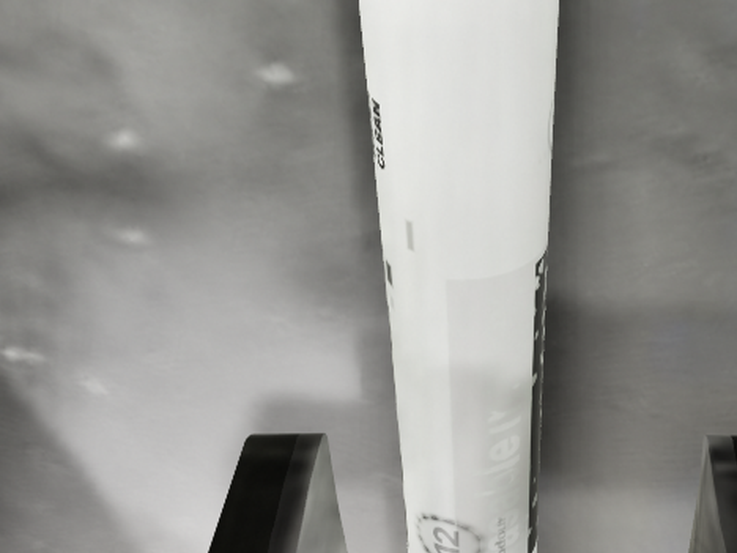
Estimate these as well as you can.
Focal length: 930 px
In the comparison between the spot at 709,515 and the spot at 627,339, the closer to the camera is the spot at 709,515.
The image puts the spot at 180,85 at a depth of 4 inches.
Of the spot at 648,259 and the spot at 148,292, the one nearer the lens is the spot at 648,259.
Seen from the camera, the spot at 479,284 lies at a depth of 3 inches.
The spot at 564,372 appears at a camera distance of 4 inches.
